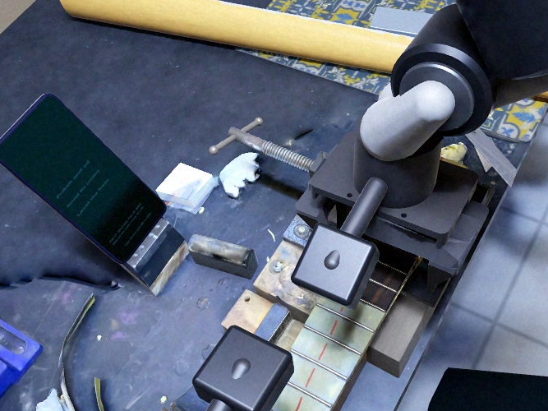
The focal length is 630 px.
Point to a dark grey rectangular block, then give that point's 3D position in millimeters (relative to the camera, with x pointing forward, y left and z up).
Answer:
[246,260], at (594, 26, -53)

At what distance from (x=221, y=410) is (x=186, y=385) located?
0.846 ft

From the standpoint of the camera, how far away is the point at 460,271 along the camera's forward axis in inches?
23.17

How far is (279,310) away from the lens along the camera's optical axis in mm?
559

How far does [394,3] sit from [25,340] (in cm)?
58.6

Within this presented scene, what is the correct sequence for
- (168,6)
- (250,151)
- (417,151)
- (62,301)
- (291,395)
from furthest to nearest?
(168,6) → (250,151) → (62,301) → (291,395) → (417,151)

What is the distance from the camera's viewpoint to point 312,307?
1.788ft

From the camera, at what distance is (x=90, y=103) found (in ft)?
2.610

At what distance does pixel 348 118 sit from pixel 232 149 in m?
0.137

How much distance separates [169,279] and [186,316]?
0.151 feet

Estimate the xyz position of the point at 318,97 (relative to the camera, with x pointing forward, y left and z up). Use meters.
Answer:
(0.742, -0.052, 0.126)

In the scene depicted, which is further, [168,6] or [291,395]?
[168,6]

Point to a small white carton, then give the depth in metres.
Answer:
(180, 188), 0.676 metres

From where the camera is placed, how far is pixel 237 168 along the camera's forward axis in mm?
685

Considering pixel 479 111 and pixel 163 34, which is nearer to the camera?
pixel 479 111

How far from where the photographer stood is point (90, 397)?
1.899 feet

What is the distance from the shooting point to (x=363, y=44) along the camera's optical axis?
71.3cm

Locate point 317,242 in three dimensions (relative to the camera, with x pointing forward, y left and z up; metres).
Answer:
(0.382, -0.027, -0.023)

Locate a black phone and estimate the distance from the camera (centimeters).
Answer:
(46, 167), 54.1 centimeters

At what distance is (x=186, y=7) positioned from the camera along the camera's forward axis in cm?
78.3

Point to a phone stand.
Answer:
(158, 267)
